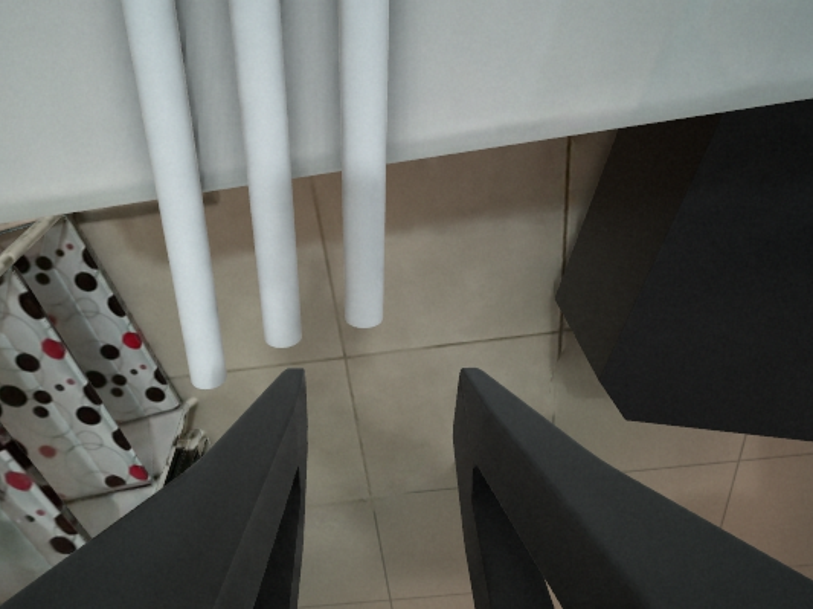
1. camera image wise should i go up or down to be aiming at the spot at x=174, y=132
up
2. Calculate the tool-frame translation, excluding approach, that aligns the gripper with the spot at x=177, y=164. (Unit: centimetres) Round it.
5cm to the left, 2cm up
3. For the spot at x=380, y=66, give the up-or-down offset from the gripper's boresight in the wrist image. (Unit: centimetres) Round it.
4cm up
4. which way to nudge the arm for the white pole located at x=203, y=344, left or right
left
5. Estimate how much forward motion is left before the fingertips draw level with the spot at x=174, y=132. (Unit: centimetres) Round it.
7cm
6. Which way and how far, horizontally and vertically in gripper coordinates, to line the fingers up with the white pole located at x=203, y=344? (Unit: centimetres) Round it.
5cm to the left, 4cm down
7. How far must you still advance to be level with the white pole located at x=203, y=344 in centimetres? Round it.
7cm
